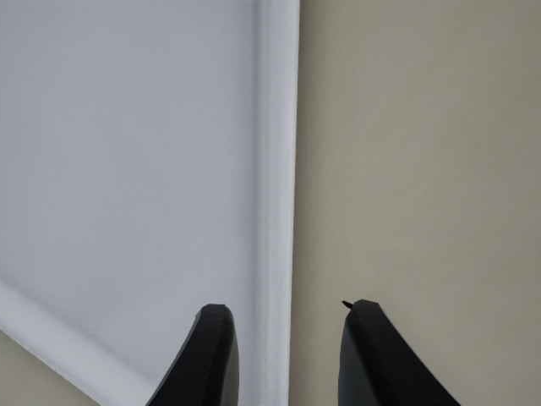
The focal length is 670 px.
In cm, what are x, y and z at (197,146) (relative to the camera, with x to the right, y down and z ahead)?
(-1.9, -1.5, 17.6)

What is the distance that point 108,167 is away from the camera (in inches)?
8.14

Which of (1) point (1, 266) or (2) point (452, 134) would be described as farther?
(1) point (1, 266)

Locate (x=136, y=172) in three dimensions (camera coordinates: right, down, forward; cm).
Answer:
(-4.0, -0.9, 19.8)

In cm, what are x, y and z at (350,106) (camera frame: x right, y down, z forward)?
(1.7, -2.1, 14.5)

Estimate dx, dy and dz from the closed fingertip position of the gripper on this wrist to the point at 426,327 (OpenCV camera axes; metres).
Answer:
(0.032, 0.002, 0.035)

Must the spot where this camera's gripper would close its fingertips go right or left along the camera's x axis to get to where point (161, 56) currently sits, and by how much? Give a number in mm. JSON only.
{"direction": "left", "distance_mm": 32}

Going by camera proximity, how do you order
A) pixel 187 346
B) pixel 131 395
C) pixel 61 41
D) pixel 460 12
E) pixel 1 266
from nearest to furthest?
pixel 187 346
pixel 460 12
pixel 61 41
pixel 131 395
pixel 1 266

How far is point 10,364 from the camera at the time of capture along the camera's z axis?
32.5 centimetres

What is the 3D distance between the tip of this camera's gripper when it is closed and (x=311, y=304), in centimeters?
5.7

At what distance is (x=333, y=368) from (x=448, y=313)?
42 mm

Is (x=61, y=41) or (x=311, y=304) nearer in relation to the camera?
(x=311, y=304)

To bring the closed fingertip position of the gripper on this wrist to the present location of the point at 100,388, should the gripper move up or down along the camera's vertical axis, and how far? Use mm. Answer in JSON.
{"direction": "down", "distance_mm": 42}

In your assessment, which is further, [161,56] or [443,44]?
[161,56]

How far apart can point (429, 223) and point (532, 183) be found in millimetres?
24

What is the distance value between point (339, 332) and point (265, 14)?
8.1cm

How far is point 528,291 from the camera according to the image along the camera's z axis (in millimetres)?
132

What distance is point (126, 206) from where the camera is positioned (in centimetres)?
20.8

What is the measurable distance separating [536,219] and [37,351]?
0.685 feet

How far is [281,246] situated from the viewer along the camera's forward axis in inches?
6.10

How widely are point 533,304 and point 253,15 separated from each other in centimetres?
8.4

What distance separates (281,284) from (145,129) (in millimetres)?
62

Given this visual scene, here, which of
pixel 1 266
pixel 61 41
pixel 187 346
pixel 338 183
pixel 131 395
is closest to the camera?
pixel 187 346

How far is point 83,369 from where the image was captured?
251mm

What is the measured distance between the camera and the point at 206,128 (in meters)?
0.172

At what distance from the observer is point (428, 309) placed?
0.149 metres

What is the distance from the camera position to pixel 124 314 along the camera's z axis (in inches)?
9.07
